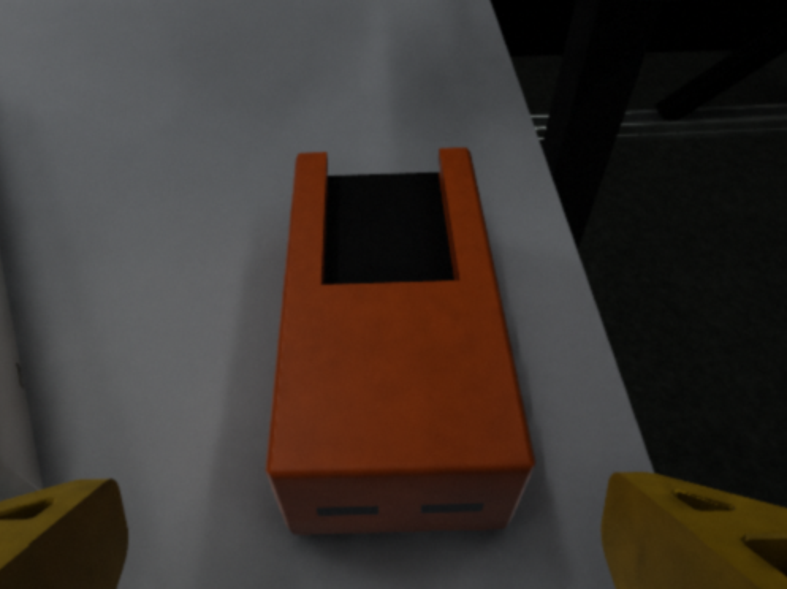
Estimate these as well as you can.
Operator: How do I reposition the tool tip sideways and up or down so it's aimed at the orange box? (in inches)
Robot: left 0.0 in / up 0.2 in
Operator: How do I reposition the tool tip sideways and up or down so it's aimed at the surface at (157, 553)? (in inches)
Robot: left 1.9 in / down 1.8 in
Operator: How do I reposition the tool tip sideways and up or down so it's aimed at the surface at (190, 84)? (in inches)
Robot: left 3.1 in / up 1.5 in
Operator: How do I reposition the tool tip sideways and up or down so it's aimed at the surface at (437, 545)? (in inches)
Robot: right 0.7 in / down 1.8 in
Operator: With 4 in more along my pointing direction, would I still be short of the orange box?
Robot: nope
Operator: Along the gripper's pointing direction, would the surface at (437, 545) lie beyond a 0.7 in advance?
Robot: yep
